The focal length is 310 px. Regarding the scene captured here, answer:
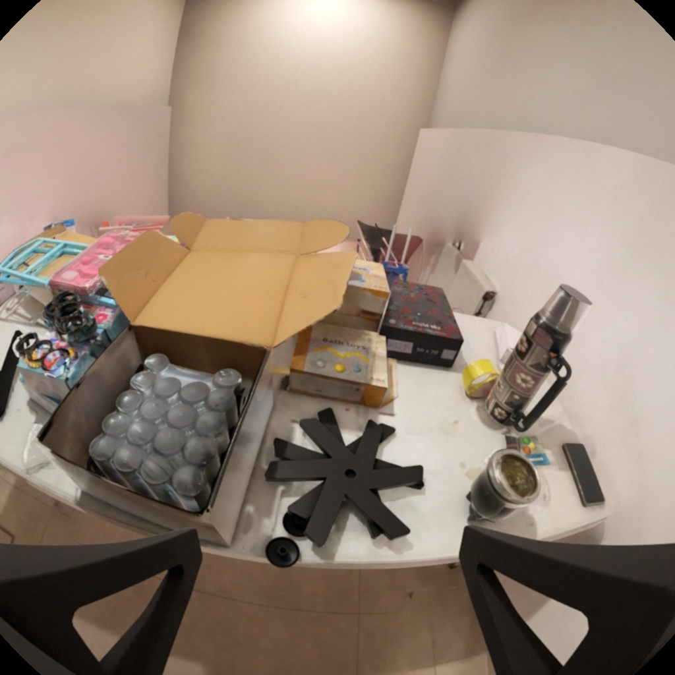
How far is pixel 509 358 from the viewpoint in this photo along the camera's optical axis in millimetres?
538

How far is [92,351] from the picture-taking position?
415 mm

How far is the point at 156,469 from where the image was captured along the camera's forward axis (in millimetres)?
305

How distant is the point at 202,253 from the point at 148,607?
2.140ft

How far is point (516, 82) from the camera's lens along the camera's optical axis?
1.059m

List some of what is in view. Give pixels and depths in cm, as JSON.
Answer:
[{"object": "black mate gourd cup", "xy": [512, 469], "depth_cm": 39.5}, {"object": "brown cardboard box", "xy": [176, 307], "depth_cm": 48.4}, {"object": "glossy rings", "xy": [76, 316], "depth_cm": 39.7}, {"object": "dark box", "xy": [416, 319], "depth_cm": 69.2}, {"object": "black round knob", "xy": [277, 549], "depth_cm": 32.6}, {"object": "patterned thermos bottle", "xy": [542, 354], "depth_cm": 45.9}]

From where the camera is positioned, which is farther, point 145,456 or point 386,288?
point 386,288

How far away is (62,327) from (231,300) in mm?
312

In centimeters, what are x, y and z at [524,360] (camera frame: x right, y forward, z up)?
(33.9, 49.1, -4.1)

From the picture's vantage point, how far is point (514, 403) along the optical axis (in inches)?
21.23

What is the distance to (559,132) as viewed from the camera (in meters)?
0.827

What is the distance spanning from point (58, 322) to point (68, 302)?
51mm

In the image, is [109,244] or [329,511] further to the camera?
[109,244]

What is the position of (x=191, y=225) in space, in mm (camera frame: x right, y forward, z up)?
(-342, 637, 263)

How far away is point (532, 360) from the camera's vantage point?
1.564ft

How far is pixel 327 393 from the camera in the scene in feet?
1.859

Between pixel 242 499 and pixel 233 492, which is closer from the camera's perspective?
pixel 233 492

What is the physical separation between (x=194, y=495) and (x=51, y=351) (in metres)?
0.356
